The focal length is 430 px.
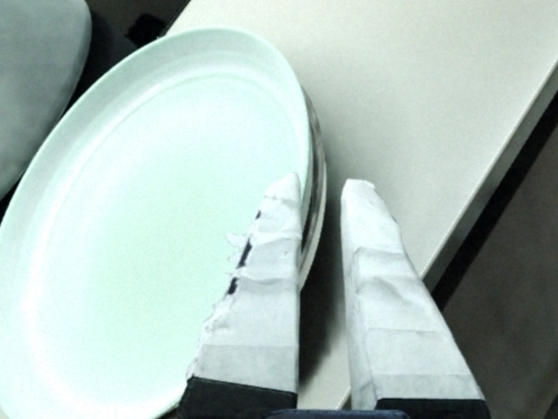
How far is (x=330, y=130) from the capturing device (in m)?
0.202

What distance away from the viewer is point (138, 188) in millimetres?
233

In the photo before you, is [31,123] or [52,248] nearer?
[52,248]

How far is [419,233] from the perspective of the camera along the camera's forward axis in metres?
0.156

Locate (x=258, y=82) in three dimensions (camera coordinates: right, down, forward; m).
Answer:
(-0.009, -0.061, 0.210)

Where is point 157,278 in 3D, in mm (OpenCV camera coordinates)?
(-55, 31, 198)

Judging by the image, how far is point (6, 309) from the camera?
9.06 inches

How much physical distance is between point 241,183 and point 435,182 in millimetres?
83

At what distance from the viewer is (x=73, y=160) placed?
26.8 centimetres

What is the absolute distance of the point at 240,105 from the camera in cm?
21.8

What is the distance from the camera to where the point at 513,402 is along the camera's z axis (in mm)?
427

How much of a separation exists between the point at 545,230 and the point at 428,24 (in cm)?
13.8

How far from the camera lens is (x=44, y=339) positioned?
222 millimetres

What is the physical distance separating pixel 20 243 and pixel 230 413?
235 mm

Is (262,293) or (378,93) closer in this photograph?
(262,293)

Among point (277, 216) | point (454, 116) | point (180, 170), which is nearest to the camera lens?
point (277, 216)

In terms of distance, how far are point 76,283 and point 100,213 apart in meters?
0.039

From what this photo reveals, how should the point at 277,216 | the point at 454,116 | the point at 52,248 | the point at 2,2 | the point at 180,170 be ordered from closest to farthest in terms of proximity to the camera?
the point at 277,216
the point at 454,116
the point at 180,170
the point at 52,248
the point at 2,2

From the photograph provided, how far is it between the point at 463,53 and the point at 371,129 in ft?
0.164

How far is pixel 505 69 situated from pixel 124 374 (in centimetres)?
20.3

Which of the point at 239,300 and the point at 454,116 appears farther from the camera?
the point at 454,116

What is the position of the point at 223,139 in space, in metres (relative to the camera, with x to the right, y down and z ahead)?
(-0.027, -0.034, 0.214)

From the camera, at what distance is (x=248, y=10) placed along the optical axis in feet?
0.950
